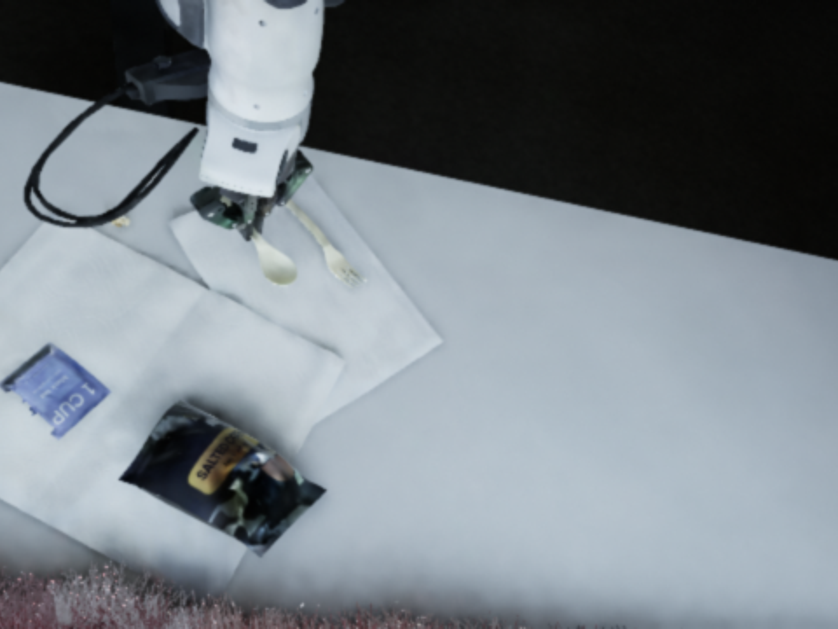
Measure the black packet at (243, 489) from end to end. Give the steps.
Actual size ≈ 15.7 cm
Endpoints: (148, 437), (296, 519)
Apparent size = √((296 − 148)² + (519 − 437)²) = 169 px
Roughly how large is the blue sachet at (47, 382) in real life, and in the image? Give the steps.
Actual size ≈ 8.1 cm
Endpoints: (24, 361), (84, 415)
Apparent size = √((84 − 24)² + (415 − 361)²) = 81 px
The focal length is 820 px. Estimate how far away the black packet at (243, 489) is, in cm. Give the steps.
Depth = focal length × actual size ÷ apparent size = 820 × 15.7 ÷ 169 = 76.2 cm
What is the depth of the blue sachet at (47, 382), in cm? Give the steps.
Depth = focal length × actual size ÷ apparent size = 820 × 8.1 ÷ 81 = 82.0 cm
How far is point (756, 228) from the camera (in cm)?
234.7
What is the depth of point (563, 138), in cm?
229.9
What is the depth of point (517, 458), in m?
0.902
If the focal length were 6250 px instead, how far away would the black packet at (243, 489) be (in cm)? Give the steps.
Depth = focal length × actual size ÷ apparent size = 6250 × 15.7 ÷ 169 = 580.6 cm
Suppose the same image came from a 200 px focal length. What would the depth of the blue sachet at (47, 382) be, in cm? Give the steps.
Depth = focal length × actual size ÷ apparent size = 200 × 8.1 ÷ 81 = 20.0 cm
